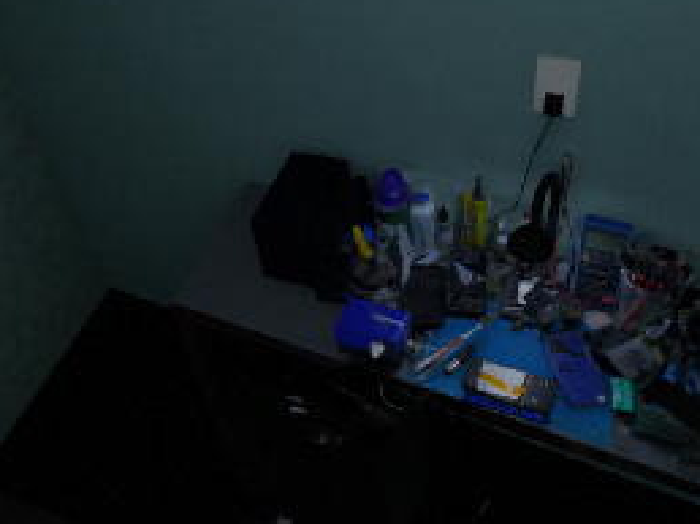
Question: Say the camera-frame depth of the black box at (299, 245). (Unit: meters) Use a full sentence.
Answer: The black box at (299, 245) lies at roughly 1.67 m from the camera.

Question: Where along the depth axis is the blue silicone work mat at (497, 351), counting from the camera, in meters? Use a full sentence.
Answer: The blue silicone work mat at (497, 351) has a depth from the camera of 1.63 m.

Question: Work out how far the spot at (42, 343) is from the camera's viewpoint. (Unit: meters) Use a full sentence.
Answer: The depth at the spot at (42, 343) is 2.54 m.

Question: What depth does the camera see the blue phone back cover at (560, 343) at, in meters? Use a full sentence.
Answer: The camera is separated from the blue phone back cover at (560, 343) by 1.63 m.

